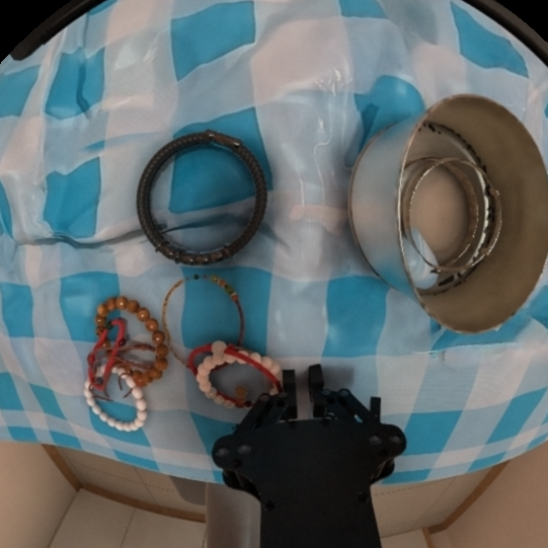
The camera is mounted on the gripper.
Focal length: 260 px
Question: the dark braided bangle near (257, 213) less than 18 centimeters from the end effector fingertips
Options: No | Yes
Answer: Yes

Question: to reach the surface at (173, 46) do the jaws go right?
Options: Yes | No
Answer: No

Question: Could you work out how far sideways the hand needs to shift to line up with the surface at (119, 246)?
Options: left by 12.5 centimeters | right by 12.5 centimeters
Answer: left by 12.5 centimeters

Question: From the wrist camera's point of view, how high or low is the surface at (173, 46) relative to the gripper's aim?
Options: up by 23.1 centimeters | down by 23.1 centimeters
Answer: up by 23.1 centimeters

Question: Lateral offset direction of the surface at (347, 181) relative to the TCP: left or right?
Options: left | right
Answer: right

Question: Quick check: fingertips to the surface at (173, 46), along the approach axis, how far?
Options: 4.2 centimeters | 9.1 centimeters
Answer: 4.2 centimeters

Question: What is the projected distance from the fingertips to the surface at (347, 181) along the approach direction in centimeters?
Answer: 1.6 centimeters

Question: What's the range from the camera to the surface at (119, 246)?
Options: 8.5 centimeters | 26.8 centimeters | 15.1 centimeters | 47.5 centimeters
Answer: 15.1 centimeters

